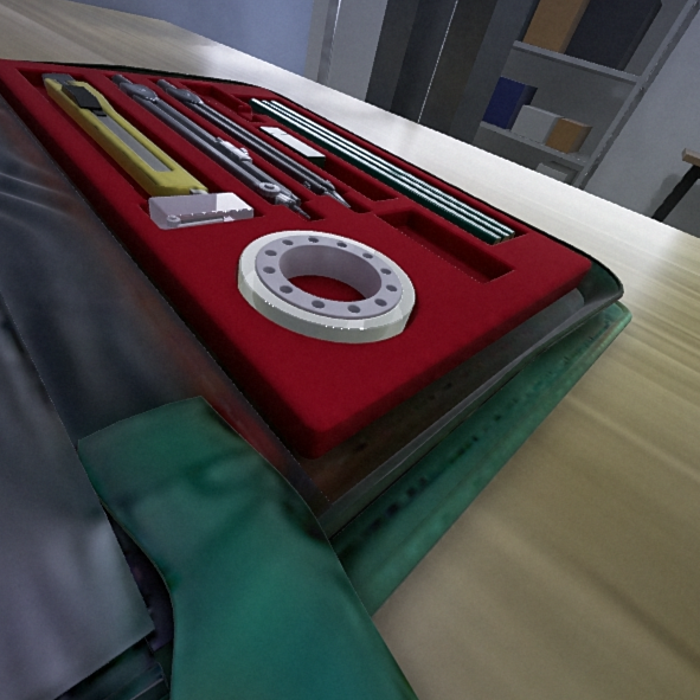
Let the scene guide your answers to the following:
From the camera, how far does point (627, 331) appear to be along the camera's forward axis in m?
0.152

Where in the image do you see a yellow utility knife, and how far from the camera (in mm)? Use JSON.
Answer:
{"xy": [133, 145], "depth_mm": 133}

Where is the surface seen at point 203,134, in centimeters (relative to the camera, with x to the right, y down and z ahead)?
(-6.1, -8.9, 15.4)

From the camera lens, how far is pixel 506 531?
0.237 feet

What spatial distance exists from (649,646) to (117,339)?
0.370 feet

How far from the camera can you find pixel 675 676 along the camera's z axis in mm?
60

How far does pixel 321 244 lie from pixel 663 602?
0.349ft

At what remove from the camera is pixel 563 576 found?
0.224 feet

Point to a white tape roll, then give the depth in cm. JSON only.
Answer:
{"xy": [339, 262], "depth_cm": 10.5}

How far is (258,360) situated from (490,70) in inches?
20.88

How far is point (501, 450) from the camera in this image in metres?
0.080

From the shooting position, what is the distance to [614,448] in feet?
0.320

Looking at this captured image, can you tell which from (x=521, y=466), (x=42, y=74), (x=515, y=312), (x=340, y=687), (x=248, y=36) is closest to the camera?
(x=340, y=687)

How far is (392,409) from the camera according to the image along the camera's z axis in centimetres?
8.2

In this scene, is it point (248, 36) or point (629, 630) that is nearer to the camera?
point (629, 630)

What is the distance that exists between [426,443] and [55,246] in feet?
0.334

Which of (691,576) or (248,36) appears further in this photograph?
(248,36)

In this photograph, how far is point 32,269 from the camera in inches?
3.33

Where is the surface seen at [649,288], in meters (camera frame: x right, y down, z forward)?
(0.159, -0.032, 0.198)
